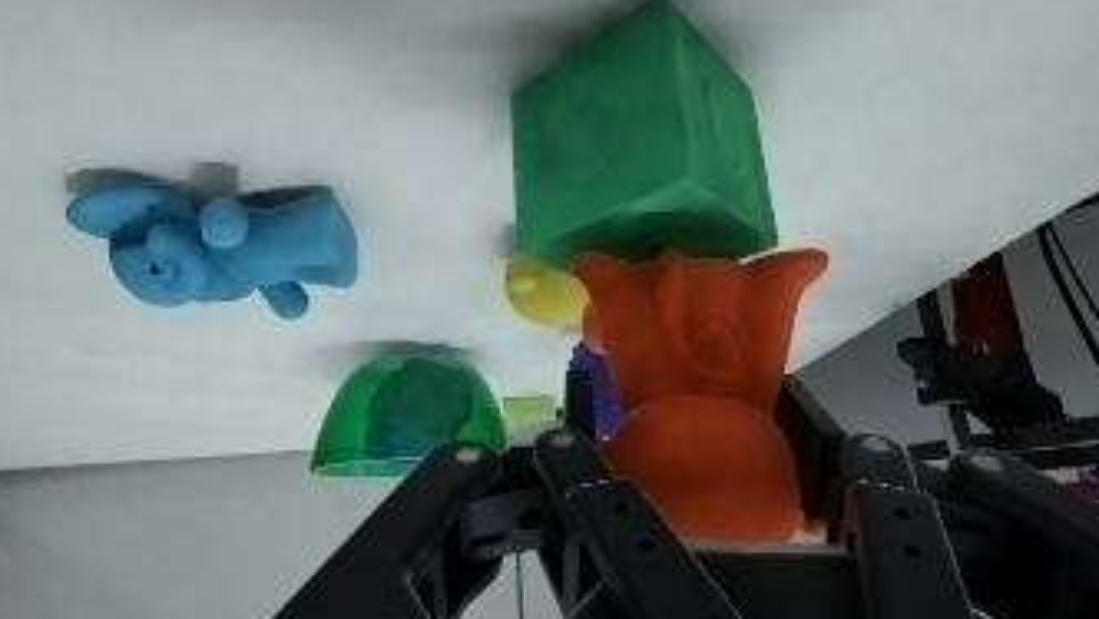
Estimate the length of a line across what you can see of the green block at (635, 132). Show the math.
Actual size ≈ 7.3 cm
Opposite edges: (513, 145), (757, 121)
Size in pixels = √((757 − 513)² + (145 − 121)²) = 245 px
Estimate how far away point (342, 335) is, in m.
0.40
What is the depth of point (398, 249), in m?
0.28
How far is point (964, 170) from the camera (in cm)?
24.7
